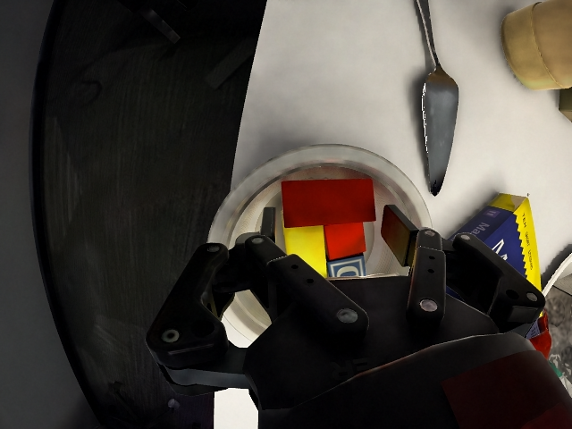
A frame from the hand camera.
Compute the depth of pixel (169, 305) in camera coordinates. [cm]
roughly 7.8cm
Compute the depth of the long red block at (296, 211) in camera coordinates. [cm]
roughly 16.3cm
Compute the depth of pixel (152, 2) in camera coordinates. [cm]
roughly 77.2cm
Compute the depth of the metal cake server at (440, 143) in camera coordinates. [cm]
roughly 20.6cm
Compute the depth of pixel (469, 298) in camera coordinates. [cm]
roughly 10.4cm
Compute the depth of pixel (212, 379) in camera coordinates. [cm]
roughly 6.8cm
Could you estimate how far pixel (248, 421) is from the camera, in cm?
roughly 30.0cm
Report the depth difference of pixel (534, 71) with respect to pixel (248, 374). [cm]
roughly 10.1cm
